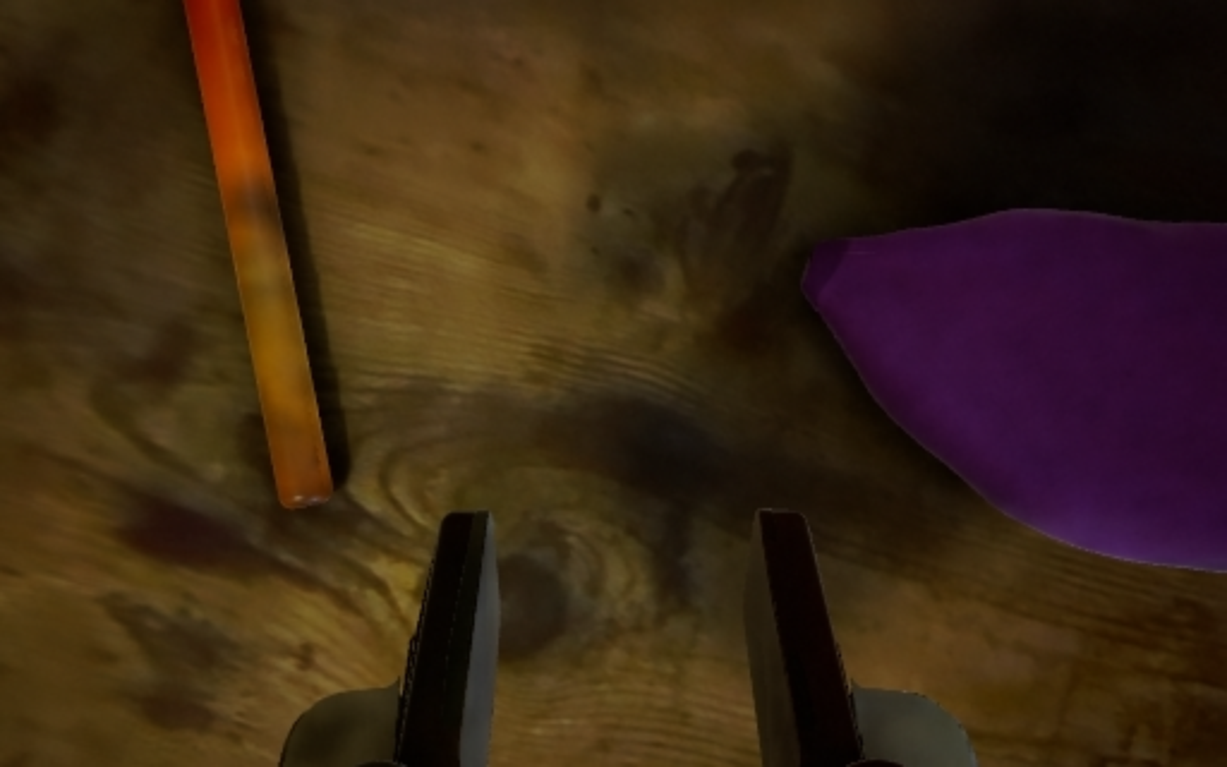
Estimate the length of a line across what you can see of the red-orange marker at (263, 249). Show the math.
Real span: about 1.2 cm
Edges: (232, 256), (284, 246)
Span in the image = sqrt((284 - 232)^2 + (256 - 246)^2) = 53 px
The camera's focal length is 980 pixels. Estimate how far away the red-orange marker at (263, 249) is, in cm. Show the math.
Distance = focal length * real span / span in the image = 980 * 1.2 / 53 = 22.2 cm
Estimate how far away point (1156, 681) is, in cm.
25.4
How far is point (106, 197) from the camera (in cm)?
22.7
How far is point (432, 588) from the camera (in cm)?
11.6
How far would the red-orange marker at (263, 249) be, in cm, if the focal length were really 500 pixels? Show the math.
Distance = focal length * real span / span in the image = 500 * 1.2 / 53 = 11.3 cm
